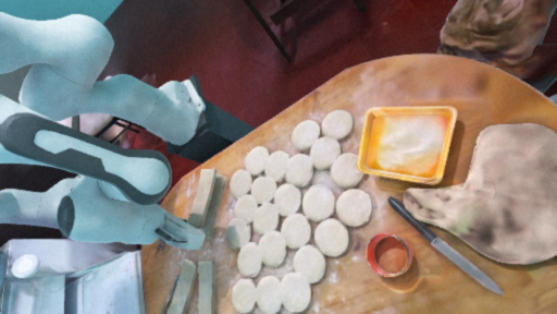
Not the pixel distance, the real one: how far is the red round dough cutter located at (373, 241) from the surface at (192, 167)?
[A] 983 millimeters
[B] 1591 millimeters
[B] 1591 millimeters
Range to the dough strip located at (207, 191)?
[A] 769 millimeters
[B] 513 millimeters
[A] 769 millimeters
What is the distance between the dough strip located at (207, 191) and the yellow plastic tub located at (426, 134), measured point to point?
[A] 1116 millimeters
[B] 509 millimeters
[B] 509 millimeters
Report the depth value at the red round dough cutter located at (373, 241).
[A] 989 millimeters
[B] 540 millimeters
[B] 540 millimeters
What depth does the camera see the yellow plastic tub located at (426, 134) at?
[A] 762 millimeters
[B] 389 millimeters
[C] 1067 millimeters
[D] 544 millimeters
[D] 544 millimeters
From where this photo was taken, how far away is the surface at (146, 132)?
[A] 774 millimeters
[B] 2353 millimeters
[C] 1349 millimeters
[B] 2353 millimeters
